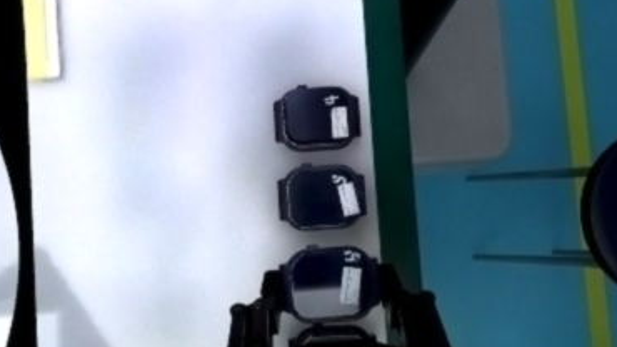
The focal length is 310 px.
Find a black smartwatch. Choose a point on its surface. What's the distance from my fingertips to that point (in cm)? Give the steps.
Where the fingertips would meet: at (329, 277), depth ≈ 17.9 cm
Black smartwatch: at (329, 294), depth ≈ 17.0 cm
Forward = object depth − fingertip depth = 17.0 − 17.9 = -0.9 cm
Right of the fingertips ≈ 0.0 cm
Down from the fingertips ≈ 0.8 cm
Total distance = √(forward² + right² + down²) = √((-0.9)² + 0.0² + 0.8²) = 1.2 cm
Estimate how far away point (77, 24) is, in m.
0.218
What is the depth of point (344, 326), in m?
0.196
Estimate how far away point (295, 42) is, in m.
0.215
